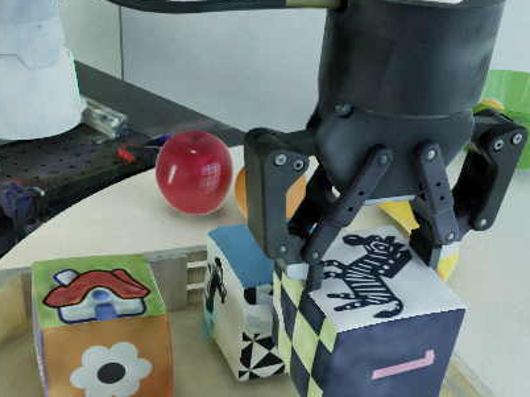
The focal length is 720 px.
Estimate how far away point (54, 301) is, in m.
0.437
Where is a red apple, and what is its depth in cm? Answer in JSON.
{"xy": [198, 182], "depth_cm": 67.1}
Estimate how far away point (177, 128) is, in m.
1.085
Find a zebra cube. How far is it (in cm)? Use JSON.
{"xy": [336, 352], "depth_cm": 35.5}
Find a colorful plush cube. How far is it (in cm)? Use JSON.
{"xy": [82, 375], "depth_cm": 43.6}
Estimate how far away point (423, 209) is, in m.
0.372
